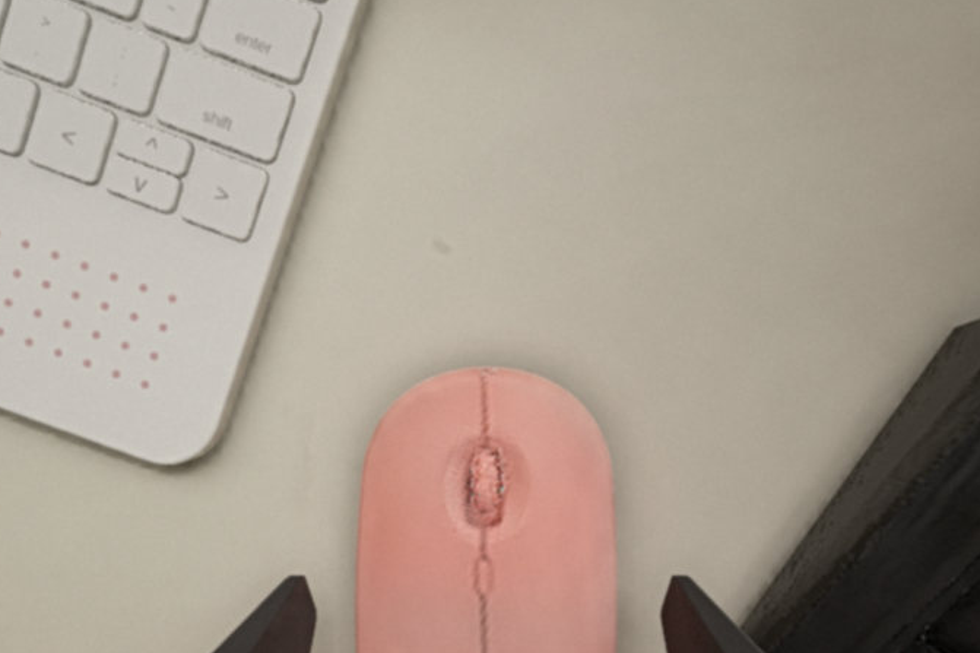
Input: Point (108, 190) is on the left or the right of the end effector?
Output: left
Input: Would you say point (63, 319) is left or right of the gripper?
Output: left
Input: Is the pink mouse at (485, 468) on the gripper's line, within 1.1 cm? Write 1 for yes and 0 for no.
Output: 0
Input: How far does the hand need to go straight ahead to be even with point (63, 319) (centimeters)? Number only.
Output: 4.3
